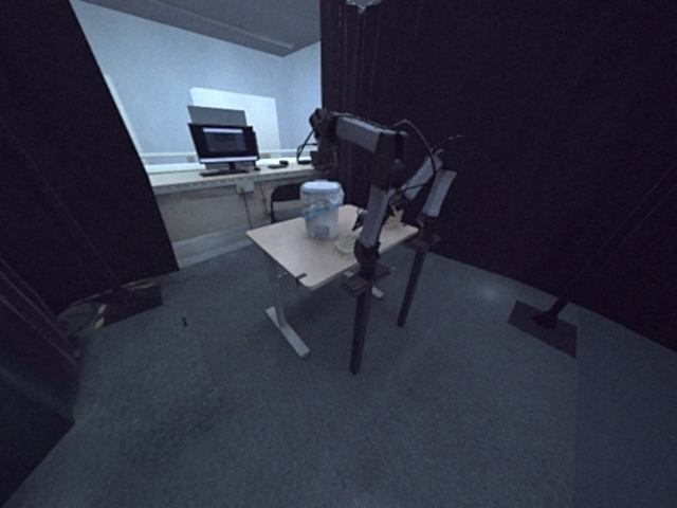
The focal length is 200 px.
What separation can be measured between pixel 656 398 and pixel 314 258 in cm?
191.7

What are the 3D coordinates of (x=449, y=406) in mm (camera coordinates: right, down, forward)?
(540, 746, 957)

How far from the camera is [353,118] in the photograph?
553 mm

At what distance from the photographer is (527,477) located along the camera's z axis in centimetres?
76.5

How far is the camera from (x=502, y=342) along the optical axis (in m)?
1.271

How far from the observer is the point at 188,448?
2.634 ft

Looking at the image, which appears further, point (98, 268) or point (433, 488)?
point (98, 268)

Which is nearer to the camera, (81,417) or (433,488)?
(433,488)

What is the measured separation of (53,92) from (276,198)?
45.71 inches

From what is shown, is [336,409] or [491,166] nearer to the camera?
[336,409]

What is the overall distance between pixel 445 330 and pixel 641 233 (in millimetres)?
1360

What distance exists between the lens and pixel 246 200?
6.715ft

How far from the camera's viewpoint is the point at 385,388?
1015 millimetres

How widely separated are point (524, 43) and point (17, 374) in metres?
3.112

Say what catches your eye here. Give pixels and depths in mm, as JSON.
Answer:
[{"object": "white trash bin", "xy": [321, 225], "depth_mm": 969}, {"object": "bin liner", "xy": [321, 201], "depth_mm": 895}]

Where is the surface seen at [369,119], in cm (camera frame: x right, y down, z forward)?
(33.3, -143.9, 209.1)

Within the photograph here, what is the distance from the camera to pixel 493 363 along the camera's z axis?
1149 mm

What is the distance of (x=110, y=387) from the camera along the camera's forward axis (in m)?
0.976
